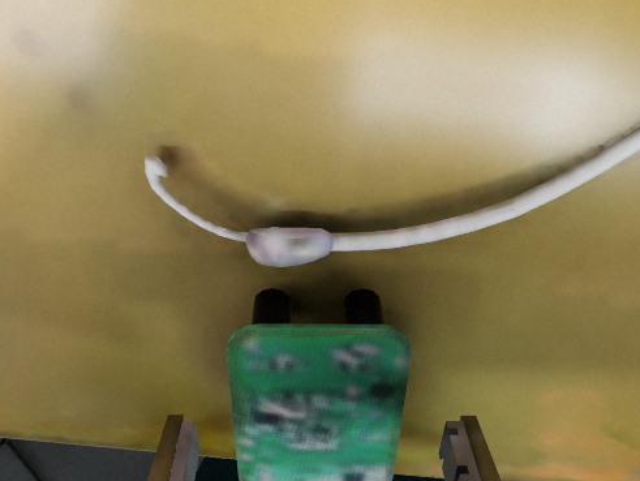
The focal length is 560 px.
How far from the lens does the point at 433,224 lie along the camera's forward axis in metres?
0.124

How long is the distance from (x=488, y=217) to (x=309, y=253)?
0.040 m

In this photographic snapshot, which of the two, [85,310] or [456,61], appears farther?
[85,310]

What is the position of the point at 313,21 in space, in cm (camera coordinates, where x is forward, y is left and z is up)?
(10.7, 0.1, 4.1)

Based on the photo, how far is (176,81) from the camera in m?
0.112

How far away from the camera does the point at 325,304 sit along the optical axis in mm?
144

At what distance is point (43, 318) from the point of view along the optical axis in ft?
0.475

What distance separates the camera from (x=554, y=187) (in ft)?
0.400

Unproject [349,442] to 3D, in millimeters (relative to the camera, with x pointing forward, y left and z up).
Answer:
(141, -8, -52)

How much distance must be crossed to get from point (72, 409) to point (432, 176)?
0.126 m

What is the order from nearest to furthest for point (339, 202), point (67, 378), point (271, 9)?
point (271, 9) < point (339, 202) < point (67, 378)

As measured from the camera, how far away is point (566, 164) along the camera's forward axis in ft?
0.410

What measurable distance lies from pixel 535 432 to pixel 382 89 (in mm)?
122

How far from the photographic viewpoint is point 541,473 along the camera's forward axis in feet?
0.614

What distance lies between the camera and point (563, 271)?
0.462 feet

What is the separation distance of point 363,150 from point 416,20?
2.7cm

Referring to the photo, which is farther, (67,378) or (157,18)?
(67,378)
